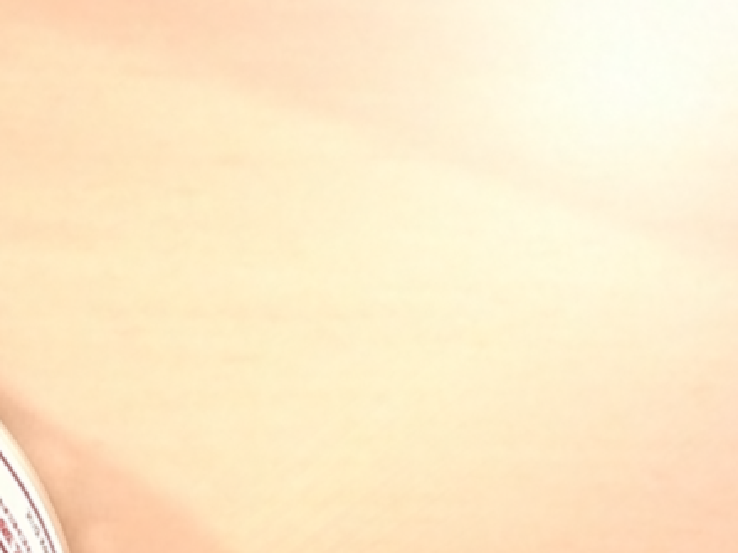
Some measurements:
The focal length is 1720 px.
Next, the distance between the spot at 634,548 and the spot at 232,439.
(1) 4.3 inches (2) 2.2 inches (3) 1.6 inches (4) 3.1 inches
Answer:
(2)
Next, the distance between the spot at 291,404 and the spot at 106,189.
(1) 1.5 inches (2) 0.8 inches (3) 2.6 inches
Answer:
(1)
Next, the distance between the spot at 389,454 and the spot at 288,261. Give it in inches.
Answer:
1.1 inches
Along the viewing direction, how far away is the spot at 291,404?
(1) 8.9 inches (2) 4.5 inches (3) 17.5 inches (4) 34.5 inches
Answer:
(1)
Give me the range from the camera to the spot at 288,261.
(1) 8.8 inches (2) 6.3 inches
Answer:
(1)
